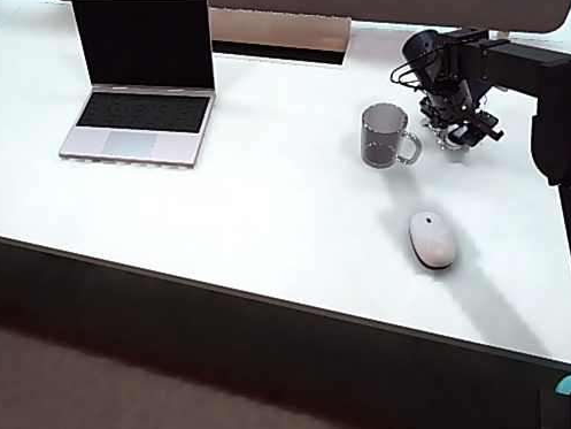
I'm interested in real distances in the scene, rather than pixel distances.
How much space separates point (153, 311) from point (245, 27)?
91.4 cm

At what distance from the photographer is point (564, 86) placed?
53.7 centimetres

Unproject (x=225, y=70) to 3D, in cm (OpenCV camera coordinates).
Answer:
(-13.5, -31.7, 113.6)

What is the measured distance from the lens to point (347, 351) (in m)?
1.548

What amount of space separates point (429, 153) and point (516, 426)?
2.801 feet

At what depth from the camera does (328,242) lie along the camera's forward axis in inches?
34.29

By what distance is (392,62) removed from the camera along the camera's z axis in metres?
1.124

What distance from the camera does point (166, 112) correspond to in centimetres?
104.8

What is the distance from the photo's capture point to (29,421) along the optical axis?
144.6cm

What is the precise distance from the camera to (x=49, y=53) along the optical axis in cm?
120.8

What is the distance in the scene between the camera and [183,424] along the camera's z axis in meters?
1.436

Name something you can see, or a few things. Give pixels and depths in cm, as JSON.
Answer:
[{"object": "desk cable hatch", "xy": [287, 33], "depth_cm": 120.0}, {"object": "smoky glass mug", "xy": [392, 122], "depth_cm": 94.2}, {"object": "laptop", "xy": [130, 123], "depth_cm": 103.4}, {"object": "white mouse", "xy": [430, 230], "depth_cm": 83.8}]

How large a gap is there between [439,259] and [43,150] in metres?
0.774

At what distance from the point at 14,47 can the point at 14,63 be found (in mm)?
68

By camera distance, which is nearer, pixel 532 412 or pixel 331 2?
pixel 331 2

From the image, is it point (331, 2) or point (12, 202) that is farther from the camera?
point (331, 2)

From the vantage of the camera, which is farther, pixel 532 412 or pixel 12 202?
pixel 532 412

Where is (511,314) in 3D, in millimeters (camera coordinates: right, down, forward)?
(317, 141, 791)
